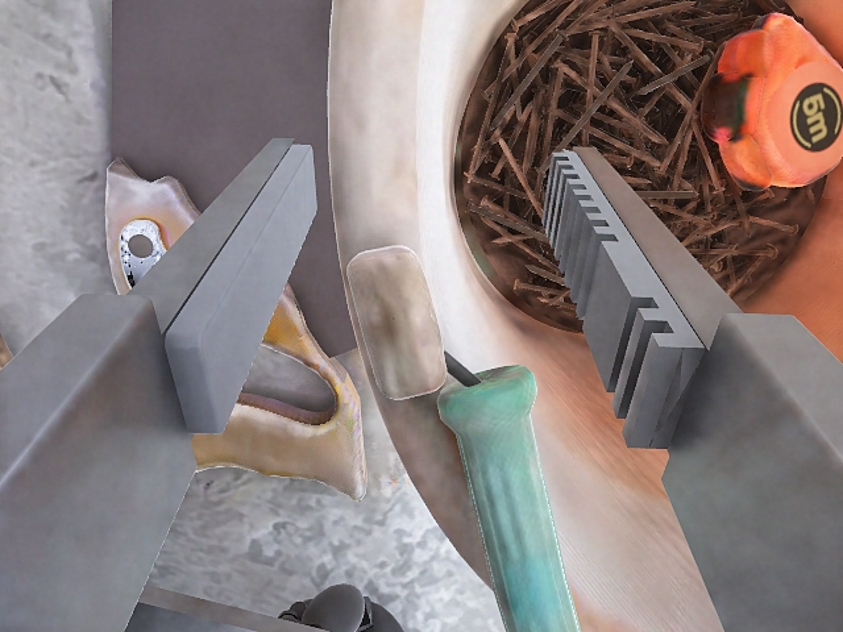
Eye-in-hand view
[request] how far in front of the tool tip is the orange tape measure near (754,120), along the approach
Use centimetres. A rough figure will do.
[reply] Close to 16 centimetres.
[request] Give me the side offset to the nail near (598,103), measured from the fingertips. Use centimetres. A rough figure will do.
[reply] My estimate is 7 centimetres right.
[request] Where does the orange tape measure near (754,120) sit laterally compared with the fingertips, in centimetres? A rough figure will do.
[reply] Approximately 14 centimetres right.
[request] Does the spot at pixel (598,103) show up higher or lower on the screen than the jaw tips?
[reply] The spot at pixel (598,103) is higher in the picture.
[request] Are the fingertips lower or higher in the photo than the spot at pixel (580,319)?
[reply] In the photo, the fingertips appear higher than the spot at pixel (580,319).
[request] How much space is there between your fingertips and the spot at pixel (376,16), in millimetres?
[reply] 29 millimetres away.
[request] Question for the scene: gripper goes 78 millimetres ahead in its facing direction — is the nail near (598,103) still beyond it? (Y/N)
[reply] Y
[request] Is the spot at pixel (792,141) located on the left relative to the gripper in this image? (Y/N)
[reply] N
